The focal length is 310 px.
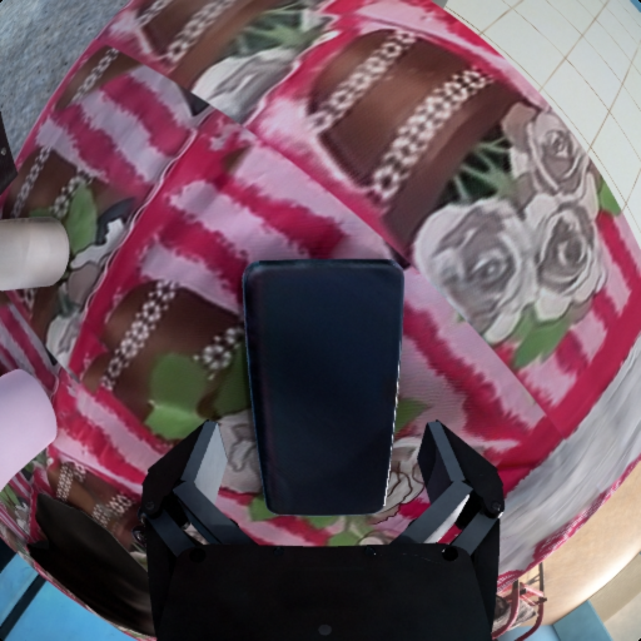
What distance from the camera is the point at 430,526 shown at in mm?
83

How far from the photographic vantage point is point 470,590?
0.167 ft

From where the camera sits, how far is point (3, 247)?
3.72 inches

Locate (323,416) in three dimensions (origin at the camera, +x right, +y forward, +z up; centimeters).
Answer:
(0.2, 15.8, -5.0)

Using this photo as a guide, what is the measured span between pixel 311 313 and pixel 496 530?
122 millimetres

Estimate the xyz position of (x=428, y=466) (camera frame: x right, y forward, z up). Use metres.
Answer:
(0.050, 0.126, -0.067)

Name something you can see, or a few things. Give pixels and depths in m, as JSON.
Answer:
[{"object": "black smartphone", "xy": [342, 361], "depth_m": 0.152}]

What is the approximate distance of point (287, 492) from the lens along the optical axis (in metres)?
0.171

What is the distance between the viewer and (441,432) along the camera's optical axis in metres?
0.126

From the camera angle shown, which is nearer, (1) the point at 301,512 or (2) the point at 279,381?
(2) the point at 279,381

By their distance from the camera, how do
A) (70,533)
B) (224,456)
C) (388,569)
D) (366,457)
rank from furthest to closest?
1. (70,533)
2. (366,457)
3. (224,456)
4. (388,569)

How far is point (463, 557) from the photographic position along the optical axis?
6.0 centimetres

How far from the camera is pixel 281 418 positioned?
6.26 inches

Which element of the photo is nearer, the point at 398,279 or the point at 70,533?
the point at 398,279

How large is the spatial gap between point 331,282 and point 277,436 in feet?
0.289

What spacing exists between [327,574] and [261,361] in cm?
10.6

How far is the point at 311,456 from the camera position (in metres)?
0.164

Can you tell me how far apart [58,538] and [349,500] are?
0.351m
